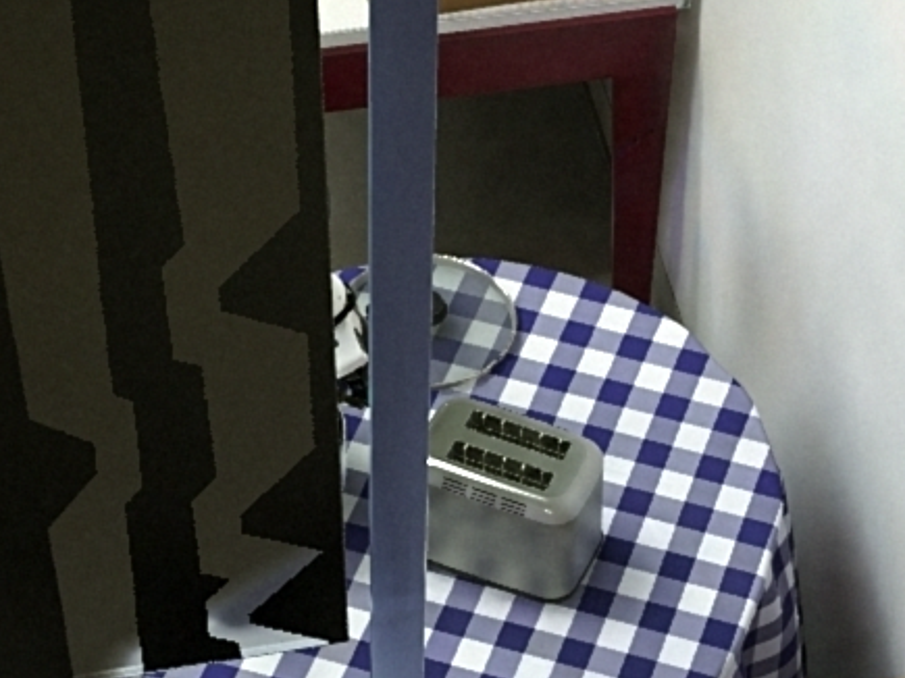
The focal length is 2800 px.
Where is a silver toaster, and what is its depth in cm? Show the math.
Position in the image: (523, 471)
Edges: (481, 583), (536, 419)
Size in pixels = sqrt((536 - 481)^2 + (583 - 419)^2) = 173 px
Real size: about 22.6 cm
Depth = focal length * real size / size in pixels = 2800 * 22.6 / 173 = 365.8 cm
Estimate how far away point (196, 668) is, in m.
3.436
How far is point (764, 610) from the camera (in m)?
3.666
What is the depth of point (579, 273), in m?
5.036
